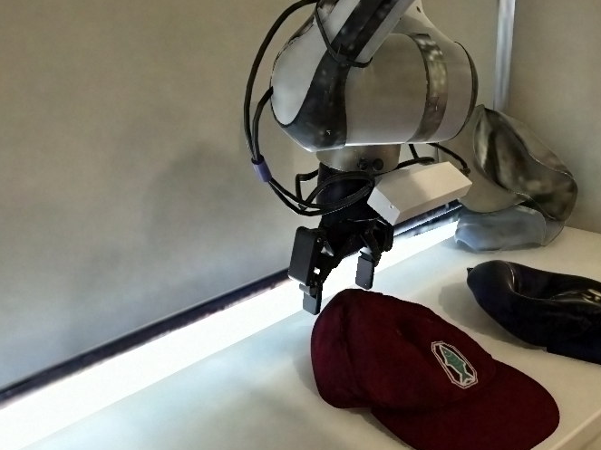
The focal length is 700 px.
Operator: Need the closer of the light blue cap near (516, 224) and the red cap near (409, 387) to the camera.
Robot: red cap
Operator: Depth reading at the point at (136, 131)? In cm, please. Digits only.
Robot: 72.7
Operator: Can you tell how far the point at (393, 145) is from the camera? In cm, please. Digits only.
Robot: 70.1
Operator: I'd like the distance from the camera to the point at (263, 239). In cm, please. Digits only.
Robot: 89.7
